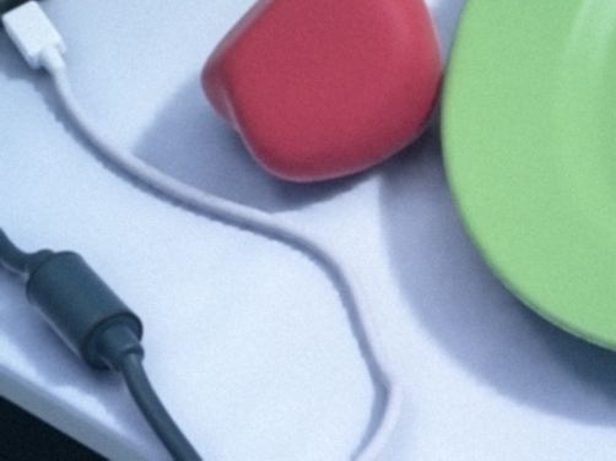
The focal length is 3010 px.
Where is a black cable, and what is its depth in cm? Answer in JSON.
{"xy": [65, 272], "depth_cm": 67.5}
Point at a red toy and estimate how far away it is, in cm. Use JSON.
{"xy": [335, 96], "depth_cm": 67.6}
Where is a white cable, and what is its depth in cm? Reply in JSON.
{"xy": [50, 44], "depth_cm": 74.2}
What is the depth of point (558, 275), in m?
0.637
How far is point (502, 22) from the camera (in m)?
0.695
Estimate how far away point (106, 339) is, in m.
0.663
